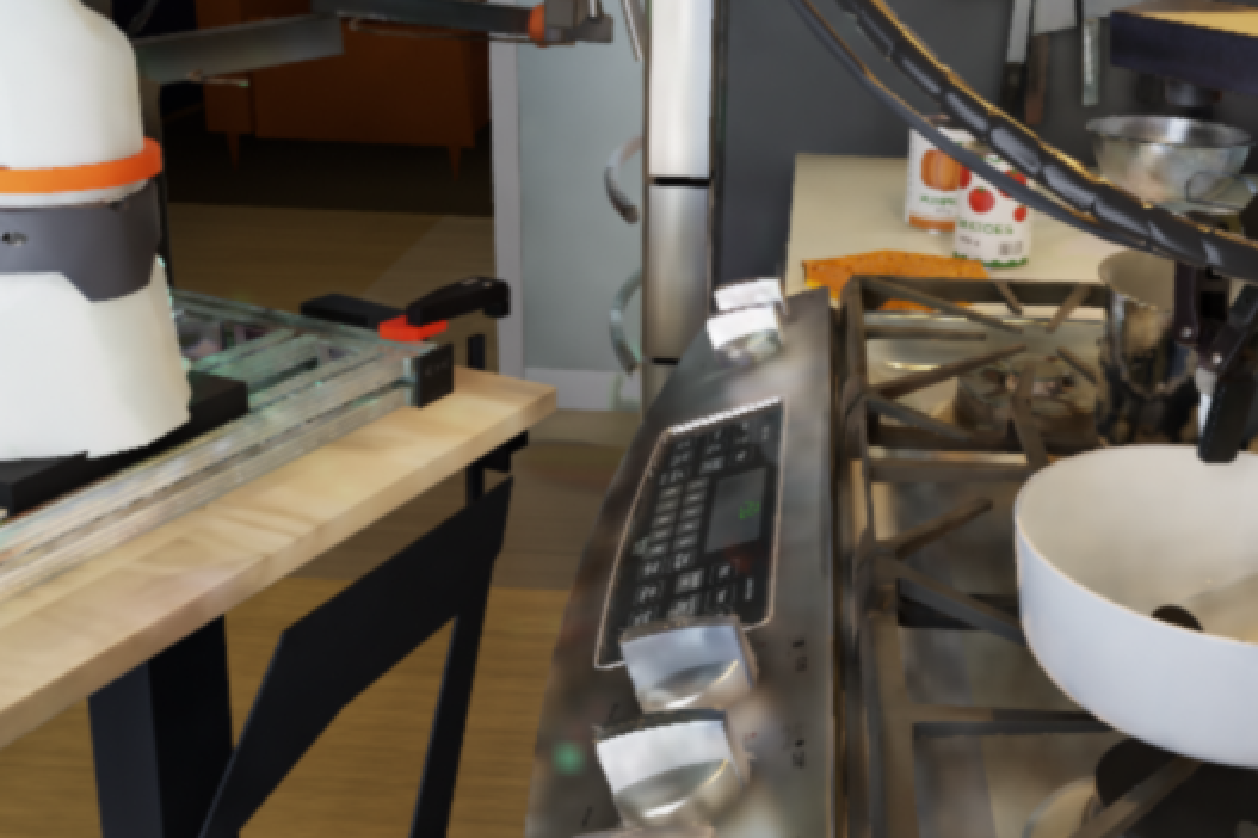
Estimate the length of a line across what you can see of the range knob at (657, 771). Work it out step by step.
Real size ≈ 5.4 cm
Edges: (609, 785), (742, 747)
Apparent size = √((742 - 609)² + (785 - 747)²) = 138 px
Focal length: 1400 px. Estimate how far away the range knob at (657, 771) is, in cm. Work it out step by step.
Depth = focal length · real size / apparent size = 1400 · 5.4 / 138 = 54.8 cm
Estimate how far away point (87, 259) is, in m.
0.754
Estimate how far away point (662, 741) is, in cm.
53.6
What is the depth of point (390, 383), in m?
1.005
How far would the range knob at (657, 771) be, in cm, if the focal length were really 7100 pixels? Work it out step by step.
Depth = focal length · real size / apparent size = 7100 · 5.4 / 138 = 277.8 cm
